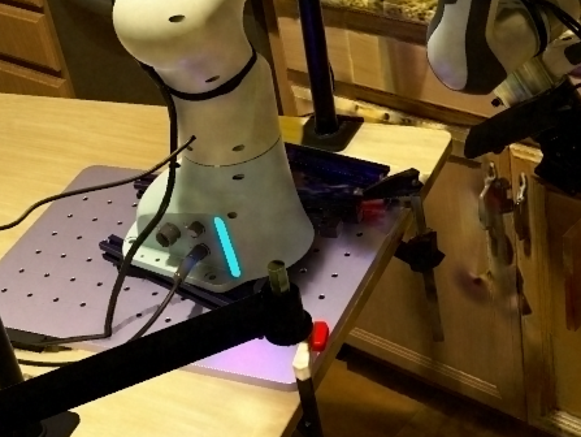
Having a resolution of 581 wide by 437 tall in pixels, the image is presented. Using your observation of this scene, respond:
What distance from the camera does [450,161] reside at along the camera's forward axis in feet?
6.27

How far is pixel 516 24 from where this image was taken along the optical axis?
1.31 m

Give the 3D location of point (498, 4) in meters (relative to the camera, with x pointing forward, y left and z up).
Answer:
(1.311, -0.220, 0.228)

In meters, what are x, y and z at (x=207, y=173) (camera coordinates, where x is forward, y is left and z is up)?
(1.268, 0.088, 0.048)

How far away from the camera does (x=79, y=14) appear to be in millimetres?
2345

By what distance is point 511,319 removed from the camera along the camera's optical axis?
78.95 inches

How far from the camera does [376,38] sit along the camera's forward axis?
6.062 feet

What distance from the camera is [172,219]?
4.347ft

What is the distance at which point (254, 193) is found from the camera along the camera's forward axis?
4.196ft

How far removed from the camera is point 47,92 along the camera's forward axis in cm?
259.9

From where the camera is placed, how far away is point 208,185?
127.7 centimetres
